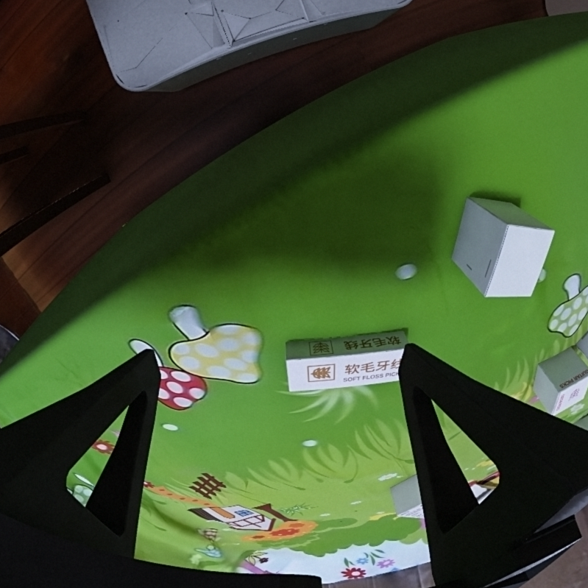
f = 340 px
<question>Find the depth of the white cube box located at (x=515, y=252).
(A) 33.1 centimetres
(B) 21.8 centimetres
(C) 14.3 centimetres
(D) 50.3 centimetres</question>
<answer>C</answer>
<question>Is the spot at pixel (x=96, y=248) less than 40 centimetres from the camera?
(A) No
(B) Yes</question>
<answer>A</answer>
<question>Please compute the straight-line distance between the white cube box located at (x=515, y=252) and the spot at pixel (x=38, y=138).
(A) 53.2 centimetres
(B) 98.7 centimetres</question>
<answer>B</answer>
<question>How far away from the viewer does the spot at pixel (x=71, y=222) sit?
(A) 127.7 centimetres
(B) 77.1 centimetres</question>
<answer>B</answer>
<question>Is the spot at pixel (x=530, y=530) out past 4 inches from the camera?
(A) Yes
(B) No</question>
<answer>B</answer>
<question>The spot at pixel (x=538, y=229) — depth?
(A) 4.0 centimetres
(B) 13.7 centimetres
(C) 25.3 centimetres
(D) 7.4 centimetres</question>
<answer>B</answer>
